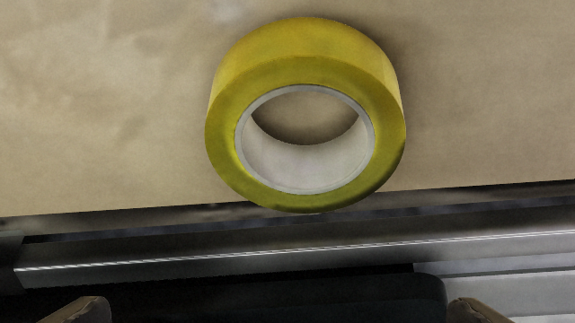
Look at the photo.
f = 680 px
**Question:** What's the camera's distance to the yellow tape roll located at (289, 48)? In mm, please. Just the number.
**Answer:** 147

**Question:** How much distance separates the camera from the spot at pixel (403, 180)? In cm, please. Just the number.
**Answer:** 19.1

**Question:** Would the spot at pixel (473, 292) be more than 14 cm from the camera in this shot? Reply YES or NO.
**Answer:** YES

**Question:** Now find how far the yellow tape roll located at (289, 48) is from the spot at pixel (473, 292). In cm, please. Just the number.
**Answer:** 11.2

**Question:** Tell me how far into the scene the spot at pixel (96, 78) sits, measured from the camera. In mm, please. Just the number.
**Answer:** 171

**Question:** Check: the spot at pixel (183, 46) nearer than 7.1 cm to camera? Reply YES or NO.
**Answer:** NO

